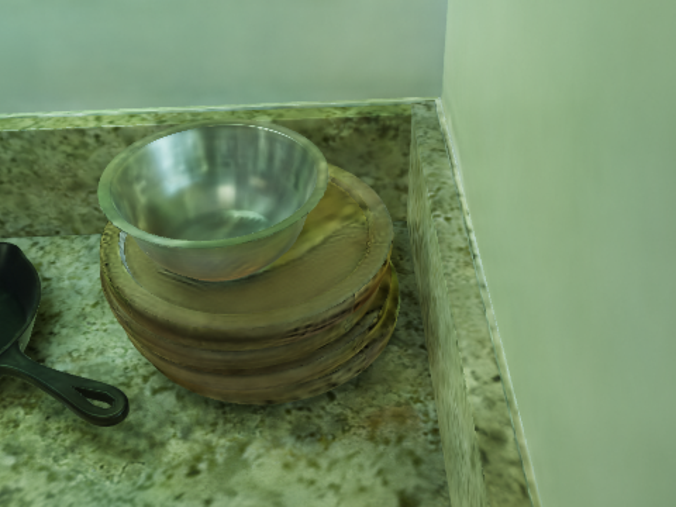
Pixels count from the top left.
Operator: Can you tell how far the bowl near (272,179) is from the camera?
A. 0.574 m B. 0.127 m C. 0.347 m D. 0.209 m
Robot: A
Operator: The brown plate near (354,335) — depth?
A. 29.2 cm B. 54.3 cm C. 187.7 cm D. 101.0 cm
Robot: B
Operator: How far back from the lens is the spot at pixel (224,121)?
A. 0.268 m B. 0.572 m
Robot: B
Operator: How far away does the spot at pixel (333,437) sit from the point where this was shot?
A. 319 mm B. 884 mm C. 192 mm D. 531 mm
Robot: D
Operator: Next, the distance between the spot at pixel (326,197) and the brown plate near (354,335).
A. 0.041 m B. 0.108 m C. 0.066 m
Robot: B
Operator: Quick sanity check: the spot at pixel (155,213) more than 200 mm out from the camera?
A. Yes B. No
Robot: A
